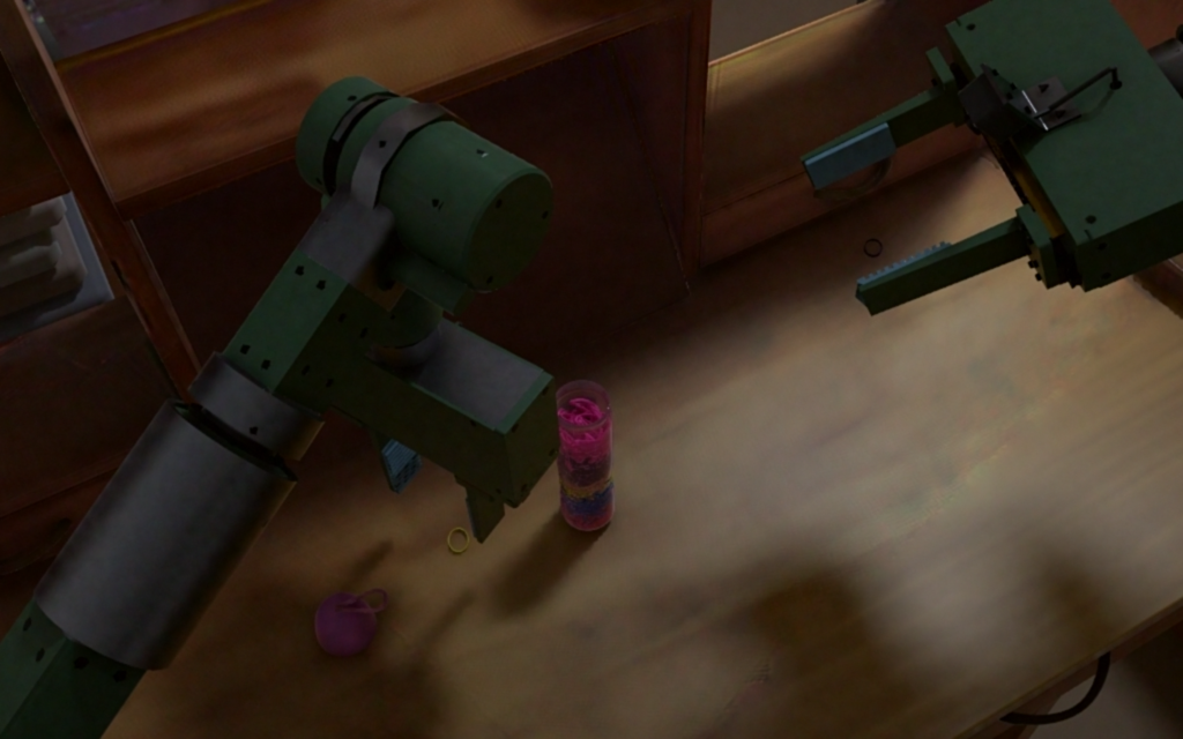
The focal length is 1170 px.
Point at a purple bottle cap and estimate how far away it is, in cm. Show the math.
Pixel: (340, 624)
Opposite edges: (315, 622), (376, 622)
Apparent size = 376 - 315 = 61 px
True size ≈ 3.7 cm
Depth = focal length · true size / apparent size = 1170 · 3.7 / 61 = 71.0 cm
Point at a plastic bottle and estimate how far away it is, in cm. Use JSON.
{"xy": [574, 464], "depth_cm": 69.8}
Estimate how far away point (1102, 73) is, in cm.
53.4
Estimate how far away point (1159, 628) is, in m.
0.831
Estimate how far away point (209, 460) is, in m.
0.436
